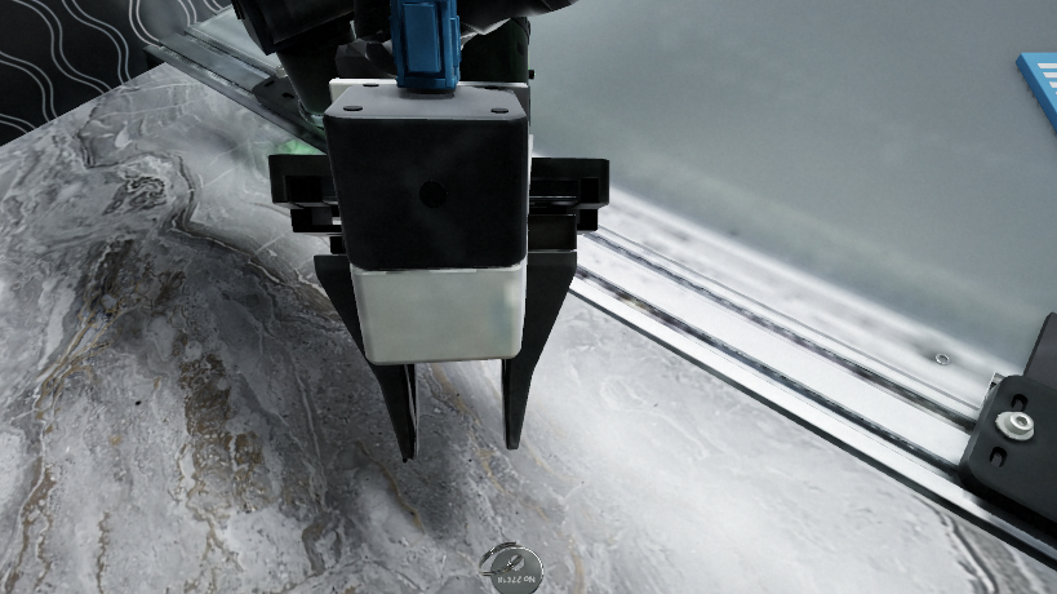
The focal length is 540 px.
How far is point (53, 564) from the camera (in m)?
0.273
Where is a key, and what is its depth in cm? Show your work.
Position in the image: (525, 580)
Endpoints: (495, 588), (539, 559)
Size in pixels = sqrt((539 - 495)^2 + (588 - 559)^2) = 53 px
Physical size ≈ 1.8 cm
Distance = focal length * physical size / size in pixels = 540 * 1.8 / 53 = 18.3 cm
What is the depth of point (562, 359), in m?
0.317
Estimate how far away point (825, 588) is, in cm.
23.8
